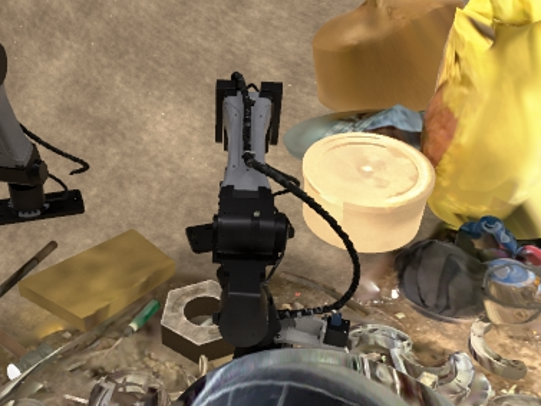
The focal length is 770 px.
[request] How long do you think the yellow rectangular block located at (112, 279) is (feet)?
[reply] approximately 0.7 ft
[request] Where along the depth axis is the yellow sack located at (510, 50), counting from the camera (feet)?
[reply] approximately 4.4 ft
